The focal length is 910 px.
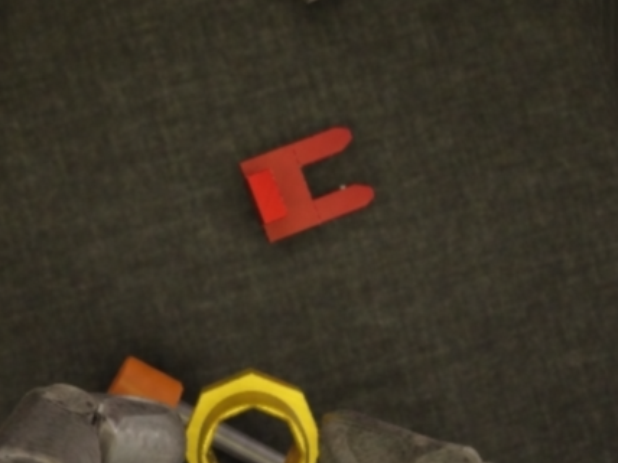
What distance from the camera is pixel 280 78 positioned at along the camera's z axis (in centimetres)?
30.4

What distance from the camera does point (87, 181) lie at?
0.293 m

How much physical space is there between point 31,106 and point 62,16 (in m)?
0.031

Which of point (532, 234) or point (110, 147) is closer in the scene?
point (110, 147)

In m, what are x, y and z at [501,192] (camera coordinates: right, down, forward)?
(0.064, -0.013, 0.314)

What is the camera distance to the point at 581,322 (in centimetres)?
31.7

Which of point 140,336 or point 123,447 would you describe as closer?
point 123,447

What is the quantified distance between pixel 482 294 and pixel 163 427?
16.6cm

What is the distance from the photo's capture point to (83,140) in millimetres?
294

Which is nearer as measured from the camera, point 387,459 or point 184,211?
point 387,459

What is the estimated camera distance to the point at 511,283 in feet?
1.027

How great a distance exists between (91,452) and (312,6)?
19.7 centimetres

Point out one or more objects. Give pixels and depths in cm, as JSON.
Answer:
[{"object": "clip", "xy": [270, 191], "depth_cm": 28.3}, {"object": "bushing", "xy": [275, 403], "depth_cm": 16.9}]

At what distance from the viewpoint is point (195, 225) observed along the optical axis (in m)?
0.298

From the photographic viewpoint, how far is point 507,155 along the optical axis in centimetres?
31.5

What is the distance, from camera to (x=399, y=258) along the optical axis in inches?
12.08

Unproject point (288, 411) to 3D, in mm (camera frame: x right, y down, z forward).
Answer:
(-4, 33, 169)

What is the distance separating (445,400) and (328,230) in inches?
2.69
